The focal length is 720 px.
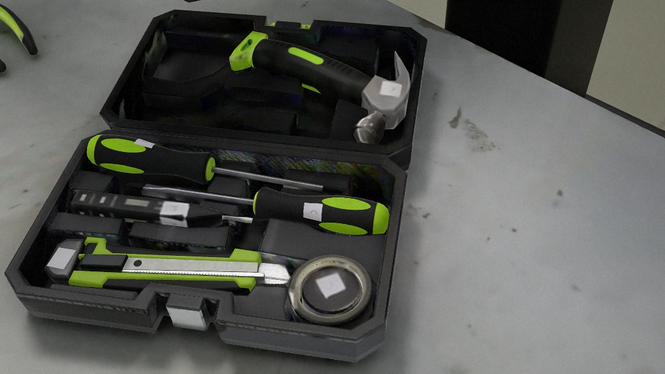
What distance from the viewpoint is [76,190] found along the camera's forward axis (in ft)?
1.72

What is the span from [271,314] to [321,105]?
0.22 meters

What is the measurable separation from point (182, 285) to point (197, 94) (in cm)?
20.1

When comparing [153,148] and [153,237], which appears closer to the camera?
[153,237]

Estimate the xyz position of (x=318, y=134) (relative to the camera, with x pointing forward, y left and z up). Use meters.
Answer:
(0.583, 0.011, 0.043)

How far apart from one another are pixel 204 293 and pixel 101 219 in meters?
0.11

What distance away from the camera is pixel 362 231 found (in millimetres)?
493

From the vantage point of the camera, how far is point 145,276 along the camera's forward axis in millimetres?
473

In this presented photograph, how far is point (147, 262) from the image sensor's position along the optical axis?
1.581 feet

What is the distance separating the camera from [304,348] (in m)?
0.44

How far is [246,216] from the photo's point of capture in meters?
0.53

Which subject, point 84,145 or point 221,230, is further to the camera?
point 84,145

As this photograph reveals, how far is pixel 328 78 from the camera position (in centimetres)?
59.1

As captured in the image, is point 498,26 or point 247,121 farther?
point 498,26

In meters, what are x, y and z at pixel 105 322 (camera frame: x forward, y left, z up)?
(0.465, 0.146, -0.087)

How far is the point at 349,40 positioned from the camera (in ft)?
2.06

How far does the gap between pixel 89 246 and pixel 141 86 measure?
0.18 metres
